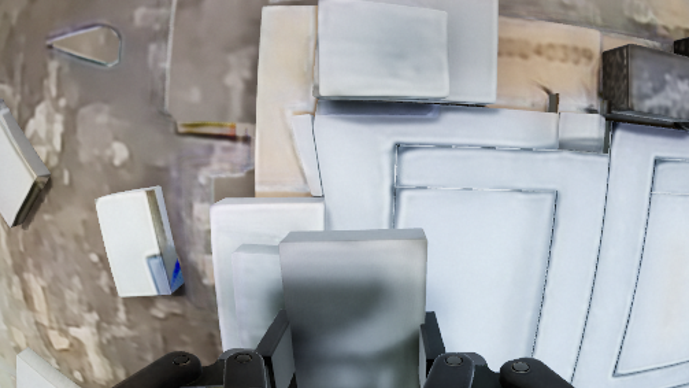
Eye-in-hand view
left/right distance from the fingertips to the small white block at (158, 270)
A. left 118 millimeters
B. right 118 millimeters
A.

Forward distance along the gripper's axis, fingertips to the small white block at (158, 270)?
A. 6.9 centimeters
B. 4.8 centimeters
B.

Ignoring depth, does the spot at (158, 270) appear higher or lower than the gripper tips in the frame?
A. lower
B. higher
B.

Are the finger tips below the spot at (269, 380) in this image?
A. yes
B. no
B.

